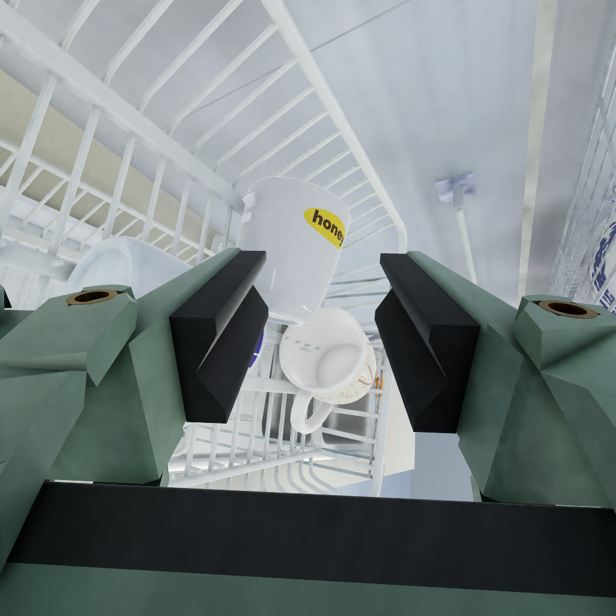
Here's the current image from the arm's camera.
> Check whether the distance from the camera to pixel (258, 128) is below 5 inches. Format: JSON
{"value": false}
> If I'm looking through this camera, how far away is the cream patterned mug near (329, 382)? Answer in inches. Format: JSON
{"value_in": 14.2}
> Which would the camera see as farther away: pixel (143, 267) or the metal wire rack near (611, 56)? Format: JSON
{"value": "metal wire rack near (611, 56)"}
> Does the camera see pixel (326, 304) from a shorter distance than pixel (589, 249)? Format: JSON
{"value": false}
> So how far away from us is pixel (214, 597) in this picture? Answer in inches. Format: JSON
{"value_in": 0.7}
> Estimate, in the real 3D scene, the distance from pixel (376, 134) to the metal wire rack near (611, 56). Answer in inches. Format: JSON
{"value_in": 9.4}
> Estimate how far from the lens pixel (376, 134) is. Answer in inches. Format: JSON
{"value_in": 17.5}
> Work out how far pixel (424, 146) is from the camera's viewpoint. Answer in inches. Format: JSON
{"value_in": 17.8}
